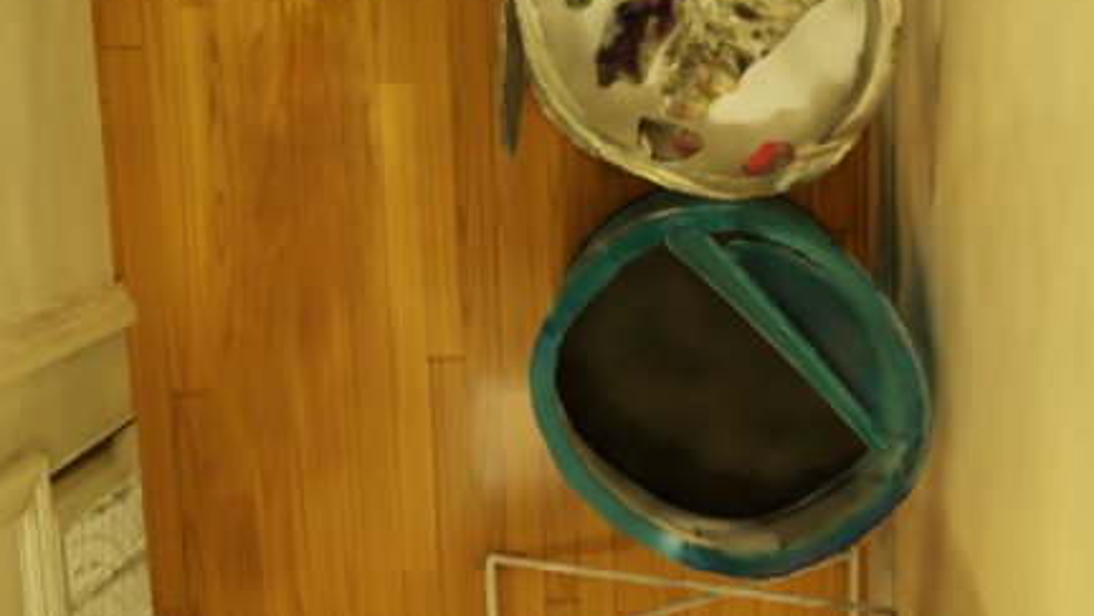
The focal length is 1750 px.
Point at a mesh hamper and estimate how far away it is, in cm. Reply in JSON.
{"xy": [854, 115], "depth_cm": 197.7}
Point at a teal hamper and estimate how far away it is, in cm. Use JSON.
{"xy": [857, 384], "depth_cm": 201.5}
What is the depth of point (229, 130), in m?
2.375
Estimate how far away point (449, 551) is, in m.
2.520
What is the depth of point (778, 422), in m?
2.241
